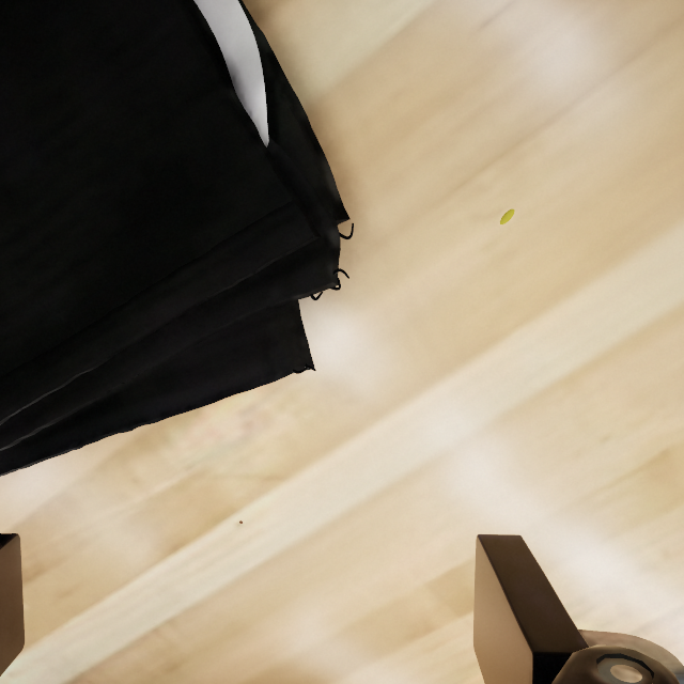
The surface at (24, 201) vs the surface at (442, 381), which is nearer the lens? the surface at (24, 201)
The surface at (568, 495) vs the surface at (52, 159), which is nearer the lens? the surface at (52, 159)
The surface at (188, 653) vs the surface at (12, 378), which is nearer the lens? the surface at (12, 378)
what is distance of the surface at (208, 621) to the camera around 30.5 cm
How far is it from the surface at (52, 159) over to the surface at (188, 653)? around 23.7 cm
